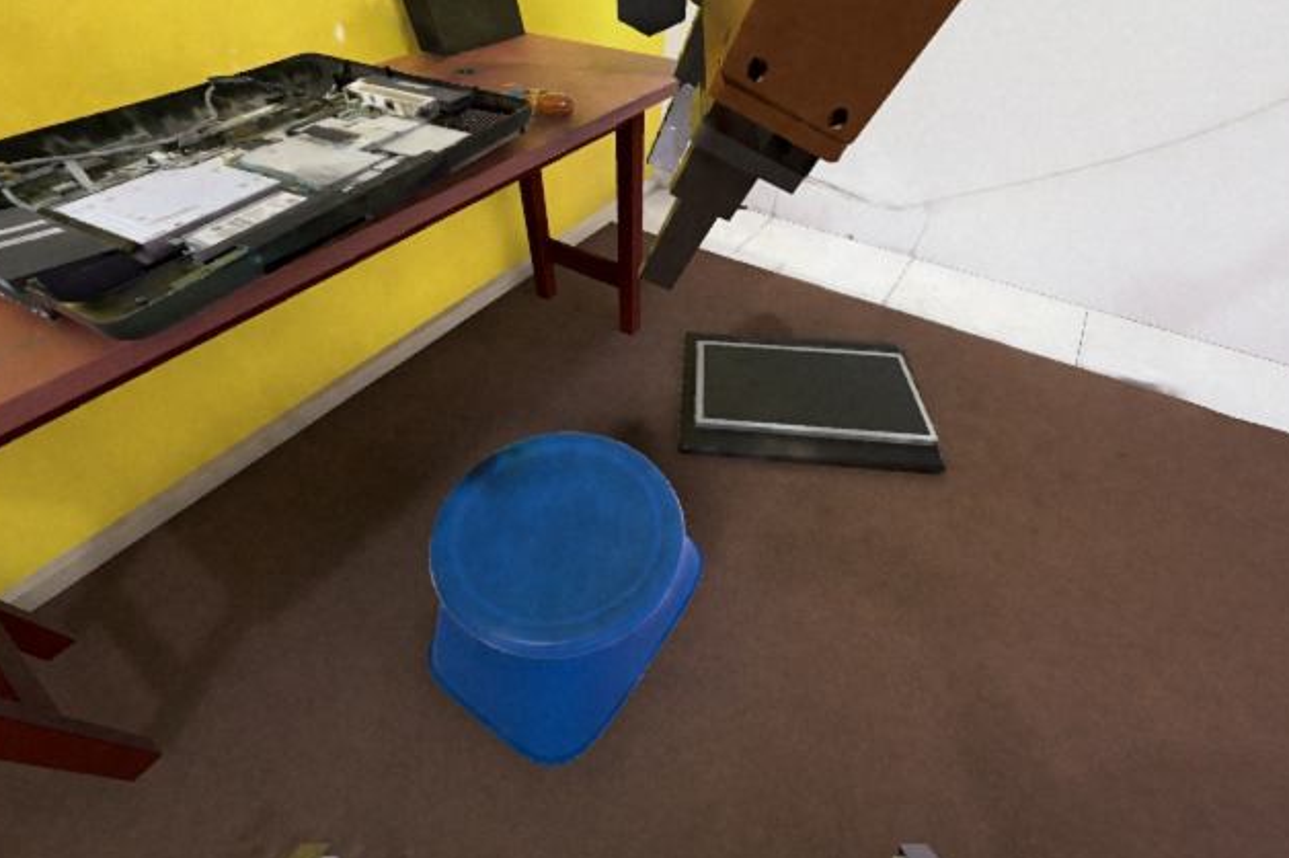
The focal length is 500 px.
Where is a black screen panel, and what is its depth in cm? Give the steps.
Position in the image: (737, 380)
Endpoints: (681, 394), (925, 410)
Size in the image = sqrt((925 - 681)^2 + (410 - 394)^2) = 245 px
True size: about 46.3 cm
Distance from the camera = focal length * true size / size in the image = 500 * 46.3 / 245 = 94.5 cm
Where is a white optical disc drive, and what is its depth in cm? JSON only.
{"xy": [159, 202], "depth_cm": 43.6}
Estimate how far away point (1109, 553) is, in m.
0.790
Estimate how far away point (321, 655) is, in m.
0.695
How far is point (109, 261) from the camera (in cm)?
37.4
